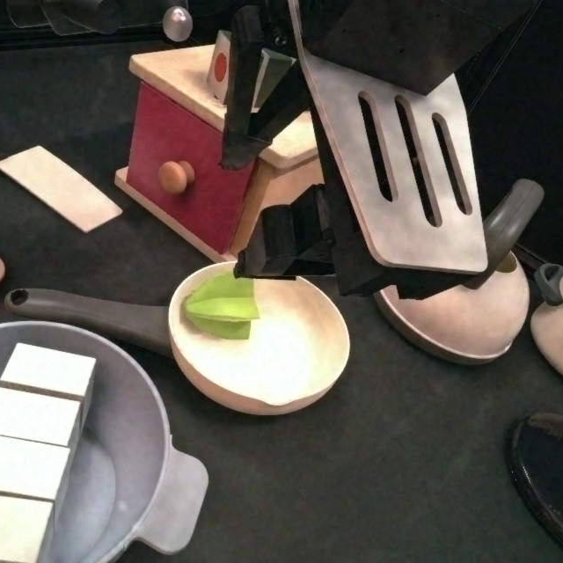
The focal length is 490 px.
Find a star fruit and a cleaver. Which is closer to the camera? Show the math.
Star fruit: at (222, 293), depth ≈ 31.8 cm
Cleaver: at (92, 210), depth ≈ 39.2 cm
Compare the depths: 31.8 < 39.2
Answer: star fruit
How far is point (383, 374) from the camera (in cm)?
35.5
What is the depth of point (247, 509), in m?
0.258
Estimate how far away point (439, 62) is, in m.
0.143
